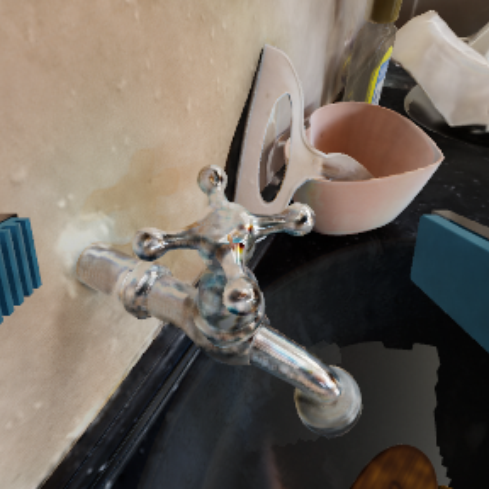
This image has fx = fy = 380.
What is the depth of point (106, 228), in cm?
18.1
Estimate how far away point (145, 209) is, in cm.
20.4
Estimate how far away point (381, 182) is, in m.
0.28
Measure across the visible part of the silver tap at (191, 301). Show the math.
Real size ≈ 13.1 cm
Edge pixels: (96, 241), (361, 410)
Size in pixels = sqrt((361 - 96)^2 + (410 - 241)^2) = 314 px
